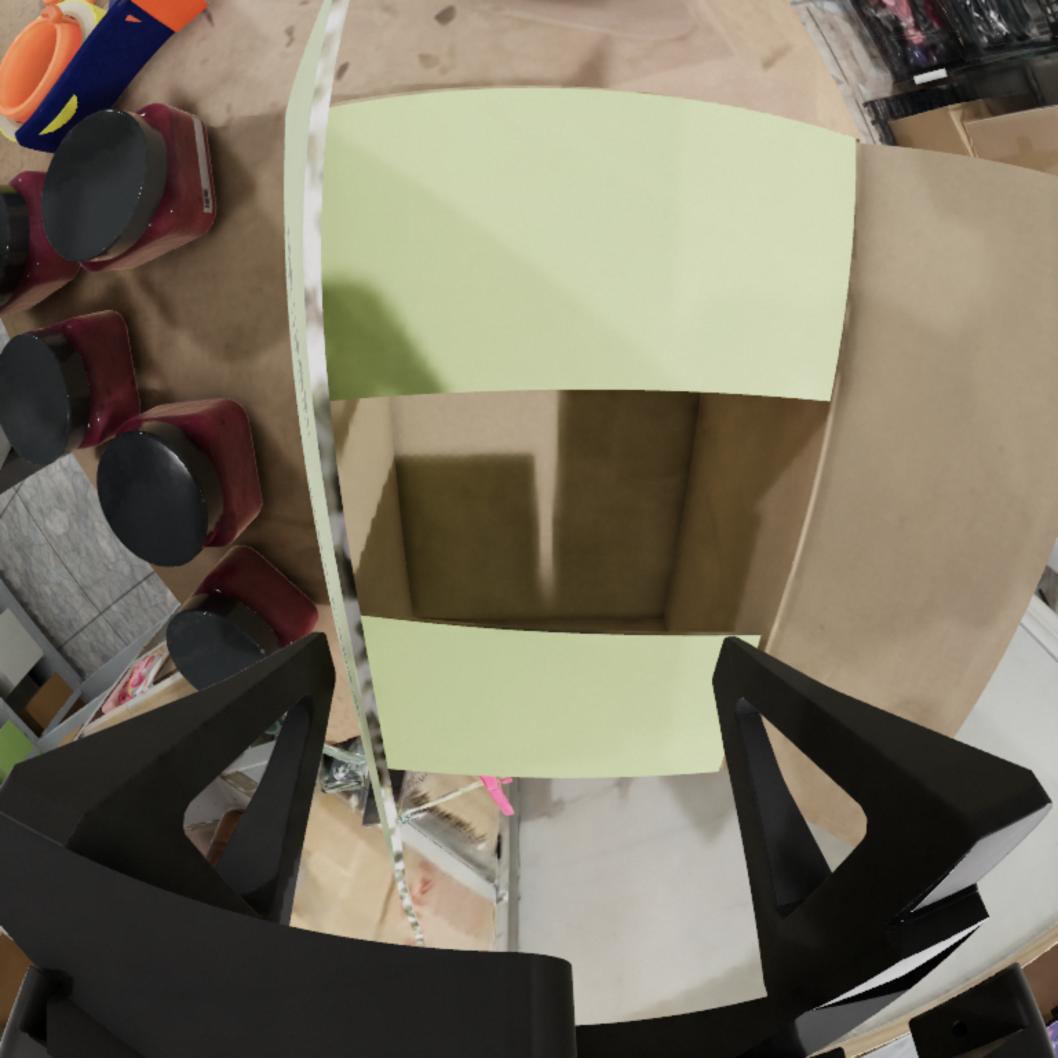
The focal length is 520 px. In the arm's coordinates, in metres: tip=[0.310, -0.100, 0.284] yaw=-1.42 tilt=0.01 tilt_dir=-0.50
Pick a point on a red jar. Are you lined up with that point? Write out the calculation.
Red jar: at (110, 339)
Where the gripper would land: (522, 420)
Error right in the image ~ -0.260 m
Error up in the image ~ 0.071 m
Image right, in the arm's axes = (cos(yaw), sin(yaw)) = (cos(-1.42), sin(-1.42)) = (0.150, -0.989)
Image up, in the arm's axes = (-sin(yaw), cos(yaw)) = (0.989, 0.150)
Move = error right * image right + error up * image up = -0.260 * (0.150, -0.989) + 0.071 * (0.989, 0.150) = (0.031, 0.268) m
Target = tip + move = (0.310, -0.100) + (0.031, 0.268) = (0.341, 0.168) m
Length of the move = sqrt(0.031**2 + 0.268**2) = 0.270 m
Lined up (within 0.02 m)? 0.270 >= 0.02, so no
